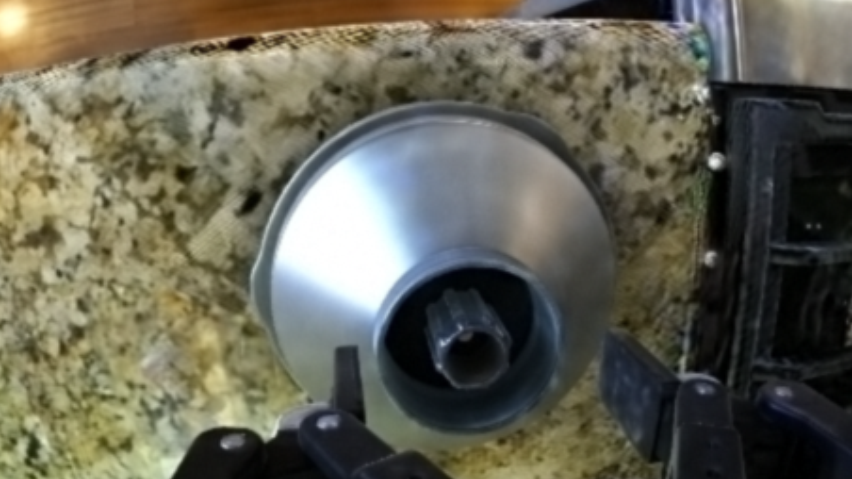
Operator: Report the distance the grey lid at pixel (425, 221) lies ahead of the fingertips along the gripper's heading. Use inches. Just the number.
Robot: 0.8
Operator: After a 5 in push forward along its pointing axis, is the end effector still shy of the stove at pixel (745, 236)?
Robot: no
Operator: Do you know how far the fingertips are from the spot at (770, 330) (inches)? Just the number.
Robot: 6.8
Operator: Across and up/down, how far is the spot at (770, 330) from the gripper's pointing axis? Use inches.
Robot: 6.2 to the right, 1.1 down
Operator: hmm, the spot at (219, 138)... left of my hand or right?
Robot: left
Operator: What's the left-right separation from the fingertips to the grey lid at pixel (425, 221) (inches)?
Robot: 0.6 to the left
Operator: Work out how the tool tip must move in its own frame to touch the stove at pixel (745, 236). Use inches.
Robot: 5.2 to the right, 0.7 up, 2.6 forward
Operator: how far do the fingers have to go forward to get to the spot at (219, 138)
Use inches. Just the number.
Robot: 3.5
